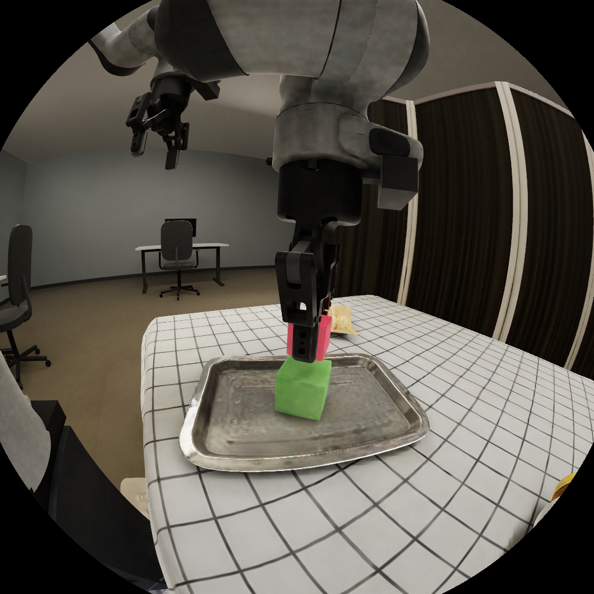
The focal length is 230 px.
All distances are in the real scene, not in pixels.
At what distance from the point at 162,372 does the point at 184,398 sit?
2.81 inches

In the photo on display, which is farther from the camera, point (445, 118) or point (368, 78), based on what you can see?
point (445, 118)

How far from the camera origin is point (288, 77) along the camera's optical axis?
0.438 feet

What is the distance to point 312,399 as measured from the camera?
0.694 ft

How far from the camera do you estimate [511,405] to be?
0.658 ft

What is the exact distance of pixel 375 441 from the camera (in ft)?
0.611

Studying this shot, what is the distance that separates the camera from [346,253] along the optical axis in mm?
1047

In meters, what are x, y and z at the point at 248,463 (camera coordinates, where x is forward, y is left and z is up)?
(0.147, 0.039, -0.134)

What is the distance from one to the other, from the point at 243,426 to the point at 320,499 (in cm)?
10.7

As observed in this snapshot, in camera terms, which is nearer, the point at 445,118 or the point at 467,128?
the point at 467,128

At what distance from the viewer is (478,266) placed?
70.5 cm

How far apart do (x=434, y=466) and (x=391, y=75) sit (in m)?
0.318

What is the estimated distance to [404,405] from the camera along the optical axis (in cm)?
22.8

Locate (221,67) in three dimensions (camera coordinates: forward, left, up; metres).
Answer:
(0.084, 0.046, 0.142)

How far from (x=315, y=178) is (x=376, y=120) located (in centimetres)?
112.7

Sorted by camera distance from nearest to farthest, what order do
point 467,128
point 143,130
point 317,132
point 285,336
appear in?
1. point 317,132
2. point 143,130
3. point 285,336
4. point 467,128

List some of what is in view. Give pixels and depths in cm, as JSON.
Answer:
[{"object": "steel tray", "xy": [359, 407], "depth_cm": 23.8}, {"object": "green cube", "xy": [296, 377], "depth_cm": 21.4}, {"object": "small pink cube", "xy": [325, 330], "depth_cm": 19.8}]

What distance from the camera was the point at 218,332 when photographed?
0.424 m
